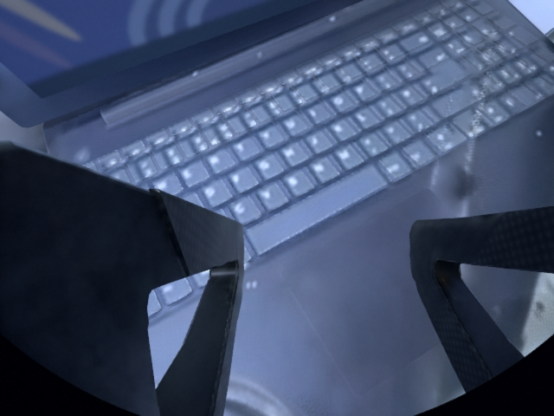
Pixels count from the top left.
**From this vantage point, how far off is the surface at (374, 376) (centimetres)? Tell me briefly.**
The surface at (374, 376) appears at a camera distance of 16.1 cm.

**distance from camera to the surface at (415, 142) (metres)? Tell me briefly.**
The camera sees the surface at (415, 142) at a depth of 0.204 m.

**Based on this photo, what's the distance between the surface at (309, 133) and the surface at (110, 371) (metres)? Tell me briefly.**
As the crow flies, the surface at (309, 133) to the surface at (110, 371) is 0.197 m.

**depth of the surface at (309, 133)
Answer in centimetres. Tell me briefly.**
The distance from the camera to the surface at (309, 133) is 20.8 cm.

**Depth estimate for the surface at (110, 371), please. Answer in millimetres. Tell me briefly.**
From the viewpoint of this photo, the surface at (110, 371) is 24 mm away.

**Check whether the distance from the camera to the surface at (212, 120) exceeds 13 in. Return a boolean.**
false

